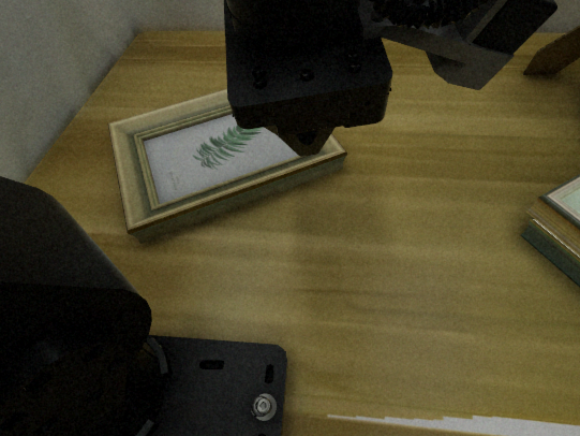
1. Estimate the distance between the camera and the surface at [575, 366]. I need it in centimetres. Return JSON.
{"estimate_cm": 19.9}
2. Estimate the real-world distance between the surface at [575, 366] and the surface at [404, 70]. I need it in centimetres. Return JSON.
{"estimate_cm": 33.4}
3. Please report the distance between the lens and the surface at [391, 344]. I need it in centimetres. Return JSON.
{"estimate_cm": 21.3}
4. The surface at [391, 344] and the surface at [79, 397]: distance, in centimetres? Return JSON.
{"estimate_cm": 17.4}
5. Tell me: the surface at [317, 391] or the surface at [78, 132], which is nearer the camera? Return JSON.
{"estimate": "surface at [317, 391]"}
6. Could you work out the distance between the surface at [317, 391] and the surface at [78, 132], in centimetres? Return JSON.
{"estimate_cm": 35.3}
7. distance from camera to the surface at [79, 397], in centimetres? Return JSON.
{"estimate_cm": 10.4}
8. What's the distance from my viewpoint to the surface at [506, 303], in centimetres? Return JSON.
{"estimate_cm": 22.4}
